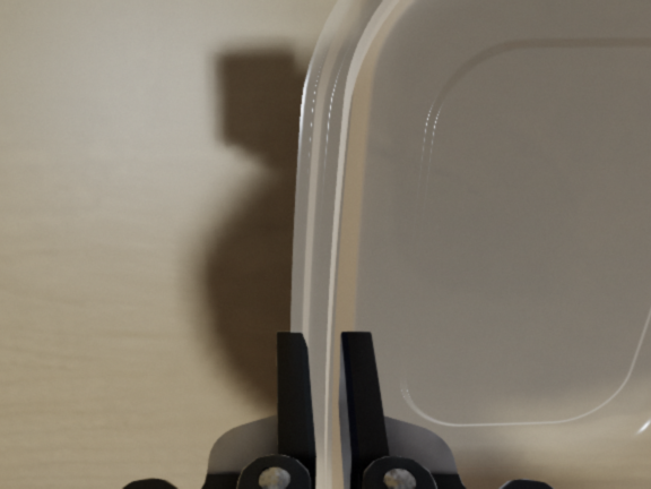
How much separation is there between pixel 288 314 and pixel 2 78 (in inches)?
4.86

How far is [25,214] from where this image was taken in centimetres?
21.4

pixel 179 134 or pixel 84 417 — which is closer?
pixel 179 134

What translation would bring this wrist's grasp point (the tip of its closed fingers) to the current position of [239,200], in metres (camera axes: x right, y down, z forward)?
(-0.029, -0.043, 0.068)

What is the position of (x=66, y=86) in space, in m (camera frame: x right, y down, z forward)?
(-0.080, -0.049, 0.195)

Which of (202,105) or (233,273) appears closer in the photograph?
(202,105)

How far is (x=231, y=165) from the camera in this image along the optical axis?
0.690 feet

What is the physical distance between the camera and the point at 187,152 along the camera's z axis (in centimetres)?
20.7

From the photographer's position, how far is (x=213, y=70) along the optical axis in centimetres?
19.6

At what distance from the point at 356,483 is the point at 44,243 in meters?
0.154

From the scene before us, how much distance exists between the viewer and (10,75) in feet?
0.632

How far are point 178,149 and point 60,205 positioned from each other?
1.80 inches

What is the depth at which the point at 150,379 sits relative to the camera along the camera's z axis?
0.249 m

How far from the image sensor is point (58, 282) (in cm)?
22.7

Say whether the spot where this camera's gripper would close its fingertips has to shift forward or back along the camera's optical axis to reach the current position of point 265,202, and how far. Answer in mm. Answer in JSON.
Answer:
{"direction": "forward", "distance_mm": 68}

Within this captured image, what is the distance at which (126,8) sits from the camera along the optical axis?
0.186m

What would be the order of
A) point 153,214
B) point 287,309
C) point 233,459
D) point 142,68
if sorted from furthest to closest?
point 287,309, point 153,214, point 142,68, point 233,459

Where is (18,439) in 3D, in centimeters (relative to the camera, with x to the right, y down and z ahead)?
(-12.7, 8.1, 26.0)

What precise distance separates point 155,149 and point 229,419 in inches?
4.59

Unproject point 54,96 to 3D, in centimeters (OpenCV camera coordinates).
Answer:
(-8.4, -4.6, 19.6)

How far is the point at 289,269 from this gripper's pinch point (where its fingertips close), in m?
0.084

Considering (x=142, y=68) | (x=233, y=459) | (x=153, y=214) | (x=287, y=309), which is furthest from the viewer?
(x=287, y=309)

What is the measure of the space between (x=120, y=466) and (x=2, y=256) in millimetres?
106

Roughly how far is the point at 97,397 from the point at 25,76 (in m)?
0.127

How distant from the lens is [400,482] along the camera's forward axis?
0.103 meters

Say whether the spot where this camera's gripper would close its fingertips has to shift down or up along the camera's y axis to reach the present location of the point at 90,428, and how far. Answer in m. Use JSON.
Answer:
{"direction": "down", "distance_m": 0.047}

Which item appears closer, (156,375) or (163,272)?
(163,272)
